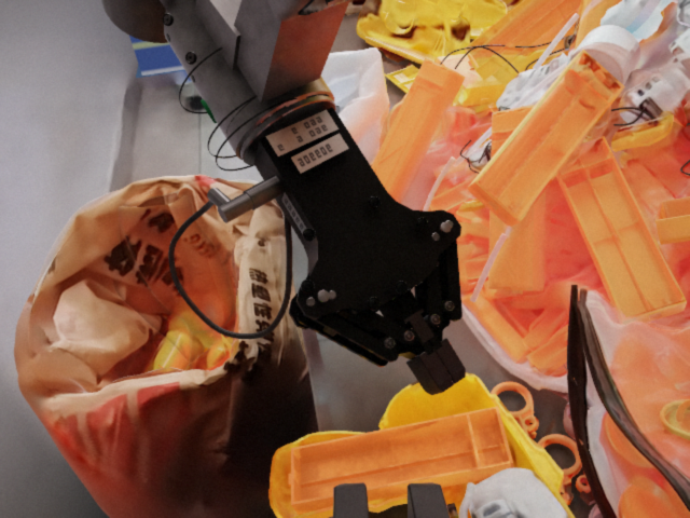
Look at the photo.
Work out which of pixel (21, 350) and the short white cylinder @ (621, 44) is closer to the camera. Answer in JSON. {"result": "short white cylinder @ (621, 44)"}
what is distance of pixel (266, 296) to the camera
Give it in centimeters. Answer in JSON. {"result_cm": 68.8}
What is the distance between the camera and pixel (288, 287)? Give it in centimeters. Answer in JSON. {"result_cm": 34.4}
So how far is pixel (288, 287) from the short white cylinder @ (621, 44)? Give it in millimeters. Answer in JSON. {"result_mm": 236}
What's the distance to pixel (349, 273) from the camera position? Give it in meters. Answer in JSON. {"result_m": 0.300}
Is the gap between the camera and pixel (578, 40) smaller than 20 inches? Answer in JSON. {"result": true}
